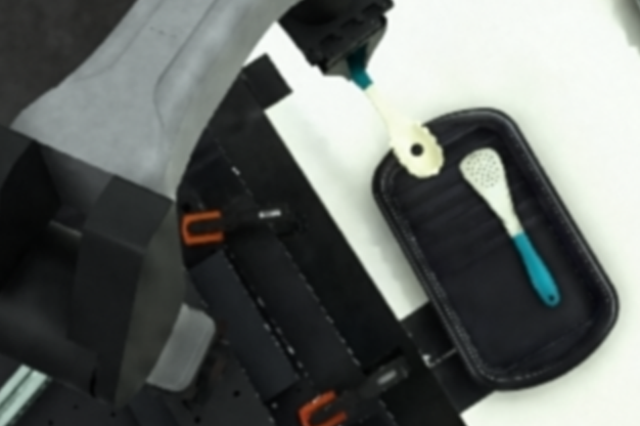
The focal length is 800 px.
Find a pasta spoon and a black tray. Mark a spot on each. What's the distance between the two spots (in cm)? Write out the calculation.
Pasta spoon: pixel (402, 141), depth ≈ 68.5 cm
Black tray: pixel (445, 213), depth ≈ 76.5 cm
Offset in the image plane ≈ 8.3 cm
Depth offset = 76.5 − 68.5 = 8.0 cm
Total distance = √(offset in the image plane² + depth offset²) = √(8.3² + 8.0²) = 11.5 cm
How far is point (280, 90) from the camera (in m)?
0.789
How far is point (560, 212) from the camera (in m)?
0.739
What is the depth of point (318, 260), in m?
1.522
